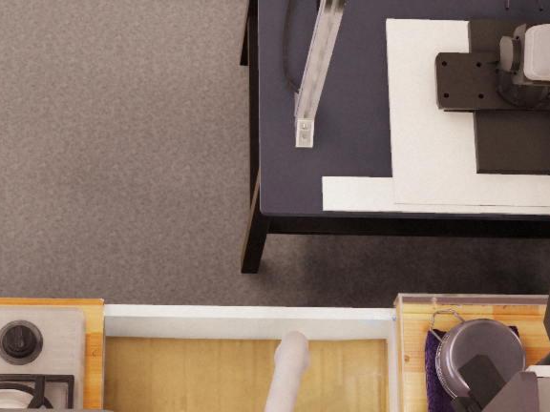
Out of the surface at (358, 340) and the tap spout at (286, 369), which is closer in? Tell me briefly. The tap spout at (286, 369), it seems.
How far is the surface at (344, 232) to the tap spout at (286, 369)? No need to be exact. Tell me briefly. I get 71 cm.
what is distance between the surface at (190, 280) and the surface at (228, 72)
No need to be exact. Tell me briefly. The distance is about 34 cm.
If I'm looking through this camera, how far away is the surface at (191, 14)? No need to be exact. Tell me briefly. I'd estimate 240 cm.
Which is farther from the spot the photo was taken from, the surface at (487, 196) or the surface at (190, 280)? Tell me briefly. The surface at (190, 280) is deeper.
